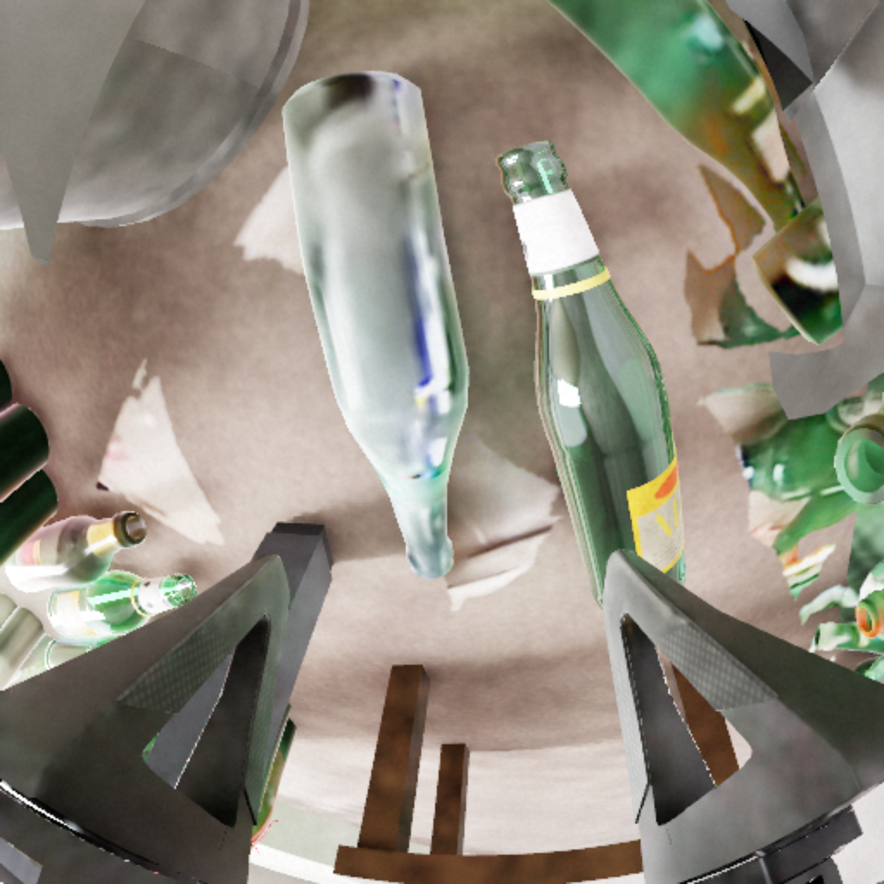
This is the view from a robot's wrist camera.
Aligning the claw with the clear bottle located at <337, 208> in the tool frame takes four centimetres to the left and eight centimetres up.
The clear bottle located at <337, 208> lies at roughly fifteen centimetres from the camera.
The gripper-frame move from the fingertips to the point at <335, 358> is five centimetres to the left, two centimetres up and eleven centimetres forward.
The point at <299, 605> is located nineteen centimetres from the end effector's fingertips.
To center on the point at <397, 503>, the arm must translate left.
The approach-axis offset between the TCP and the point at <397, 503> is twelve centimetres.
